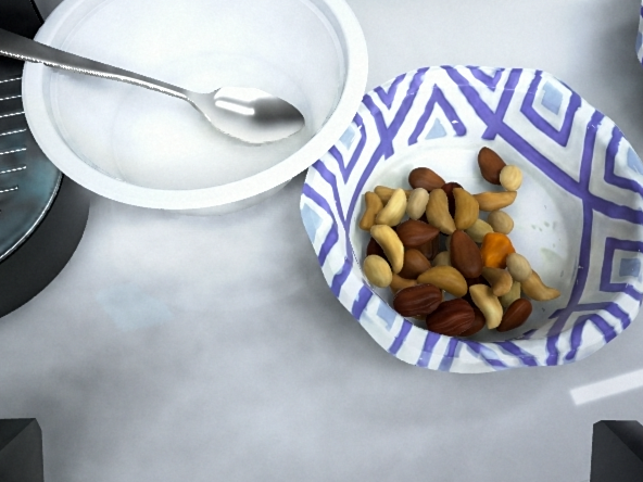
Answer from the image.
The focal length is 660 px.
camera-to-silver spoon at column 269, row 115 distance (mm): 348
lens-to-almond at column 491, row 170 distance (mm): 323
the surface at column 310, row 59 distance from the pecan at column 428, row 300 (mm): 140
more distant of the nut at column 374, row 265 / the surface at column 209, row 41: surface at column 209, row 41
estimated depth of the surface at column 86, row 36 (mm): 323
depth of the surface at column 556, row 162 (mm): 319
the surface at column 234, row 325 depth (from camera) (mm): 298
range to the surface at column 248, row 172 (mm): 335
